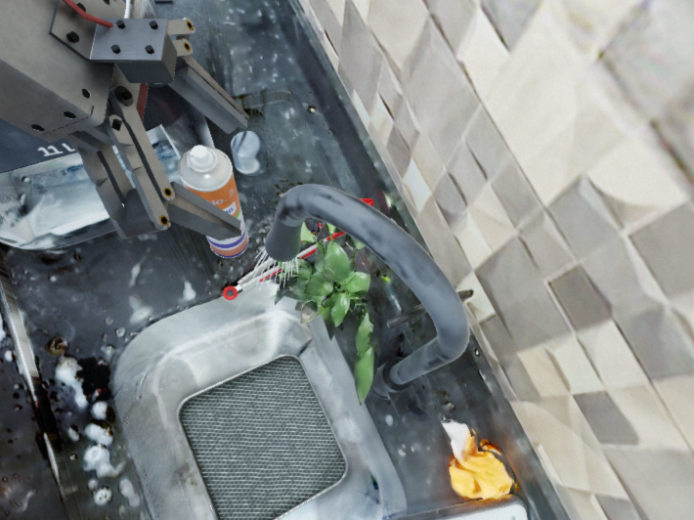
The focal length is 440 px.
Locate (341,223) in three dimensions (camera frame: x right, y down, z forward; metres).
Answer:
(0.000, -0.025, 0.327)

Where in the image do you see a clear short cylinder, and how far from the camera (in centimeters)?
[257,161], 74.1 centimeters

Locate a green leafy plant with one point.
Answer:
(337, 295)

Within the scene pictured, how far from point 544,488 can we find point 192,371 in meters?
0.613

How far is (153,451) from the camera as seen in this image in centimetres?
68.1

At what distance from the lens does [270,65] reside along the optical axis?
836mm

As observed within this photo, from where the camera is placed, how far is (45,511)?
1.817 feet

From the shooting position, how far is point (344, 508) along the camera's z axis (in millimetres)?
755

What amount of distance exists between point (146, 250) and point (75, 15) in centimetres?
50.7

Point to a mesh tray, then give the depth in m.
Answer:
[233, 448], 0.775 m

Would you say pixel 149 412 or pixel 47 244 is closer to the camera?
pixel 47 244

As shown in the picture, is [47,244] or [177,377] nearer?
[47,244]

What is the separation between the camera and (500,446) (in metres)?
0.624

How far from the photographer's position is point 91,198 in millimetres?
667

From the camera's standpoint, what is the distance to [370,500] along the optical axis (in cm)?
75.7

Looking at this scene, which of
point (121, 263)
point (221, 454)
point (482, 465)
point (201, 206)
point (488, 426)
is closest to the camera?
point (201, 206)

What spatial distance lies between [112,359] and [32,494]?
0.171 metres

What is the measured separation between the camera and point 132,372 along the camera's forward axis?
2.287 ft

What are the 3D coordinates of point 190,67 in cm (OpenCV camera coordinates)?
(-10.2, -12.9, 32.5)

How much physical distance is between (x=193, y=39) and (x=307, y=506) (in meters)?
0.839

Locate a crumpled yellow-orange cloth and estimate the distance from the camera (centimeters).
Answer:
[471, 468], 58.4 centimeters
